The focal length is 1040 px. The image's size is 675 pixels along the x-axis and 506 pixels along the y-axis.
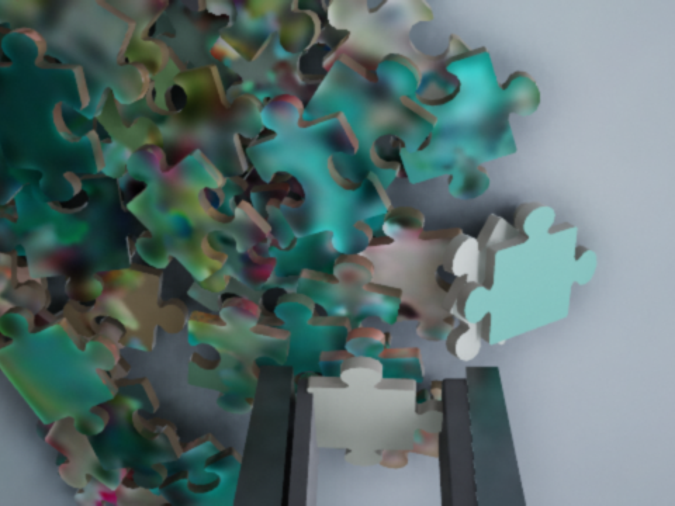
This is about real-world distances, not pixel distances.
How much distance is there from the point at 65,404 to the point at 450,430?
0.057 m

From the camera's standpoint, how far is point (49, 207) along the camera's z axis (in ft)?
0.449

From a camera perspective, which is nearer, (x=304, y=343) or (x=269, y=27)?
(x=269, y=27)

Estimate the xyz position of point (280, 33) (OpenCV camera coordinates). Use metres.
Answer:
(-0.006, -0.024, 0.114)

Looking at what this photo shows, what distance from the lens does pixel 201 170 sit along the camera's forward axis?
121 millimetres

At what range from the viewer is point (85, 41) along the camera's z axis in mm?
120

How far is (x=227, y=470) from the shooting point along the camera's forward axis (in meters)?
0.153

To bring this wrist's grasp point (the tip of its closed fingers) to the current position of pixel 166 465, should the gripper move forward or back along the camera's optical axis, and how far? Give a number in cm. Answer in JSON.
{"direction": "forward", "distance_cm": 2.0}

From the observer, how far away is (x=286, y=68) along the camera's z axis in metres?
0.121

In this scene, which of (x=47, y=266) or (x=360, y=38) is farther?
(x=47, y=266)

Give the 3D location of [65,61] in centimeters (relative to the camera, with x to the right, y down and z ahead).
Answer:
(-3.2, -2.2, 12.2)

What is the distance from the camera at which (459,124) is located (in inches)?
4.70

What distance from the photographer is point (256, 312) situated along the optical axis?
132 mm

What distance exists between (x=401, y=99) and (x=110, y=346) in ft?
0.180

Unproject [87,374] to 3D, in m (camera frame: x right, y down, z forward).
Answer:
(-0.034, 0.017, 0.144)

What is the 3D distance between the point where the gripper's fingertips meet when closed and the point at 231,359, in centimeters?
2.1

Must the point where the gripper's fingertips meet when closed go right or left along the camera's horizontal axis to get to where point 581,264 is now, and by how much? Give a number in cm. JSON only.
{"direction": "right", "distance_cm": 2.6}

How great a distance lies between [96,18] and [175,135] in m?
0.016

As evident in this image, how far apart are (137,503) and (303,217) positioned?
0.208 feet

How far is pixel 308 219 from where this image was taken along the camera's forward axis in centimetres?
12.6

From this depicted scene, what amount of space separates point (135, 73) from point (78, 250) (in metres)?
0.031

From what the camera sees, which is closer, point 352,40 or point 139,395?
point 352,40

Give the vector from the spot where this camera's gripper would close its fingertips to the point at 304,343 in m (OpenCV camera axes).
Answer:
(-0.010, -0.009, 0.002)

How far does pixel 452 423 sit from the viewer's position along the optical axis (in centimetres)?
12.4
